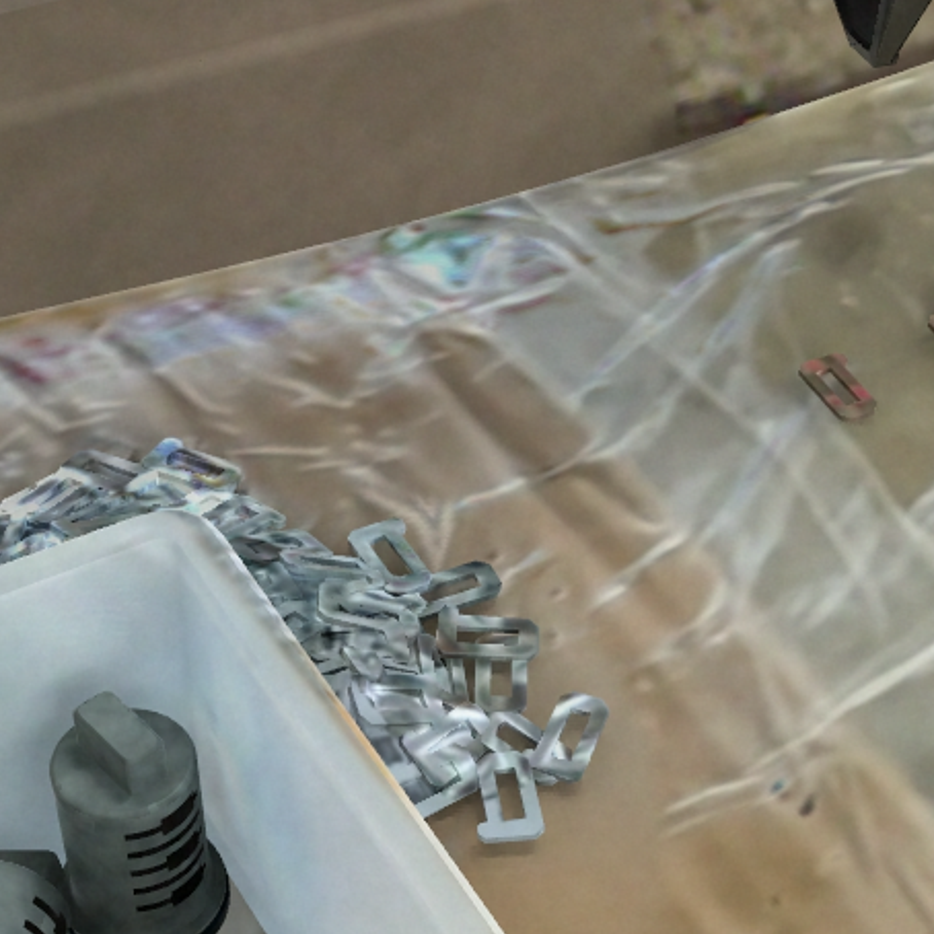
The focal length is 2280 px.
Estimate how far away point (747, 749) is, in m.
0.258
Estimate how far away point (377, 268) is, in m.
0.304
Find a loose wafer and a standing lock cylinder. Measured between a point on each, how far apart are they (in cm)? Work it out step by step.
Loose wafer: at (840, 371), depth: about 29.9 cm
Standing lock cylinder: at (122, 819), depth: about 21.0 cm
Offset across the image: about 8.7 cm
Depth offset = 29.9 - 21.0 = 8.9 cm
Straight-line distance = sqrt(offset across the image^2 + depth offset^2) = sqrt(8.7^2 + 8.9^2) = 12.4 cm
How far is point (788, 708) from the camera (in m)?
0.262
